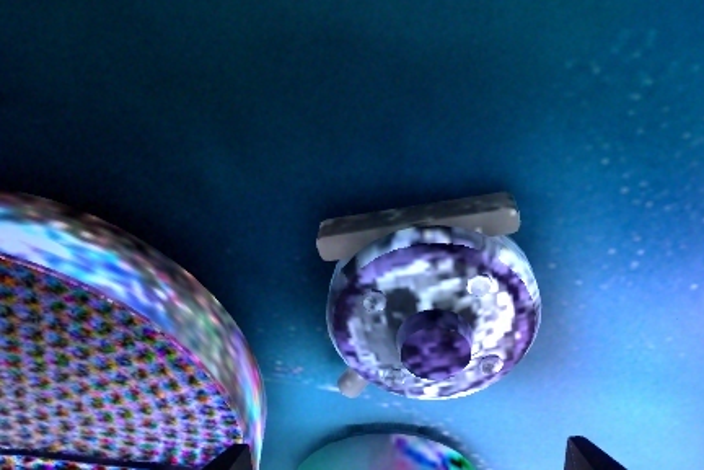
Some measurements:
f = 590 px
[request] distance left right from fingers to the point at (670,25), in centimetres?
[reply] Right 5.3 cm.
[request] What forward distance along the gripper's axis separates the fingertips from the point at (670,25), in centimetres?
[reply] 3.7 cm.
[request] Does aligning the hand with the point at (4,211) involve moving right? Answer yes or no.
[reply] No.
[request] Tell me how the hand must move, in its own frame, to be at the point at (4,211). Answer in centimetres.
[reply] Left 8.7 cm, up 3.9 cm, forward 3.5 cm.
